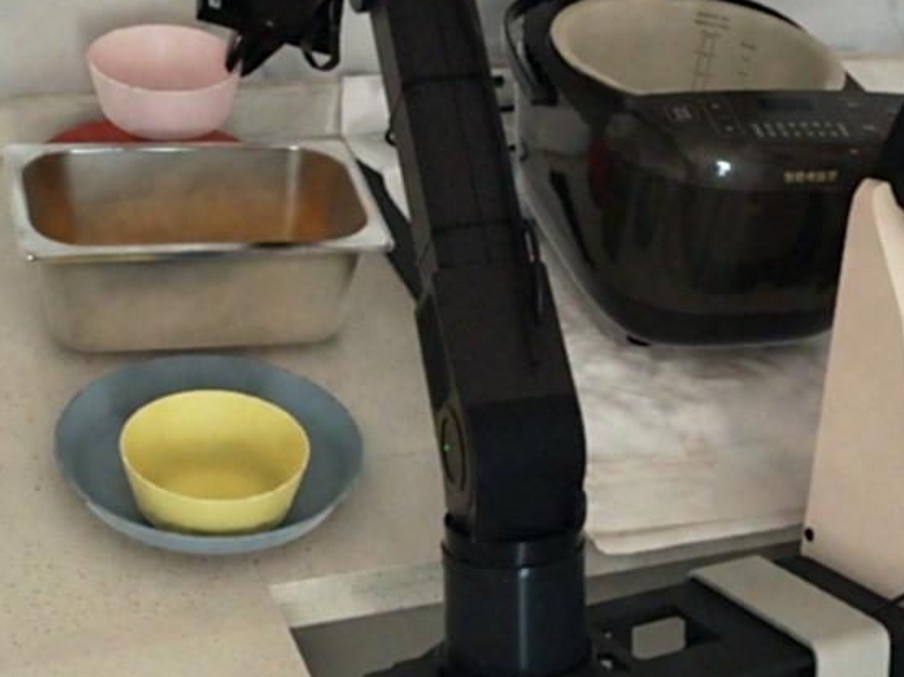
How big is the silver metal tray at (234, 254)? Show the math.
Physical size ≈ 25.7 cm
Edges: (18, 248), (393, 243)
Size in the image = √((393 − 18)² + (248 − 243)²) = 375 px
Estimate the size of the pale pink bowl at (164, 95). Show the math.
Physical size ≈ 10.6 cm
Edges: (95, 82), (236, 82)
Size in the image = 236 − 95 = 141 px
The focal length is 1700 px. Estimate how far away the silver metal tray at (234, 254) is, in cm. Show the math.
Distance from the camera = focal length × physical size / size in the image = 1700 × 25.7 / 375 = 116.5 cm
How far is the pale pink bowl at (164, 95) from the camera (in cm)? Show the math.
Distance from the camera = focal length × physical size / size in the image = 1700 × 10.6 / 141 = 127.8 cm
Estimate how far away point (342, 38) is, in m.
1.49
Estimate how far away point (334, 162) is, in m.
1.29
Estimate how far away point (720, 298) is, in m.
1.24
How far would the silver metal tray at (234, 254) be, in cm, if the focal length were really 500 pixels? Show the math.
Distance from the camera = focal length × physical size / size in the image = 500 × 25.7 / 375 = 34.3 cm
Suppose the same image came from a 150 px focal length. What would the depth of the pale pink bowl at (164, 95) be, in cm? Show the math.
Distance from the camera = focal length × physical size / size in the image = 150 × 10.6 / 141 = 11.3 cm
